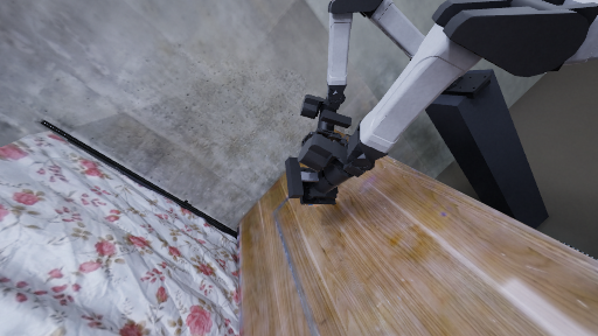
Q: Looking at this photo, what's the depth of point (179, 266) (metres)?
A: 0.742 meters
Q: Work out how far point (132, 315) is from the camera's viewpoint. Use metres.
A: 0.539 meters
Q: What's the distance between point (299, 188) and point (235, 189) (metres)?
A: 0.785 meters
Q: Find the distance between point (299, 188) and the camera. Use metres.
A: 0.472 meters
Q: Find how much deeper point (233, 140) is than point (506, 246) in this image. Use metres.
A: 0.702 meters
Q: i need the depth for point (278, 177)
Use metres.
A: 1.212 meters
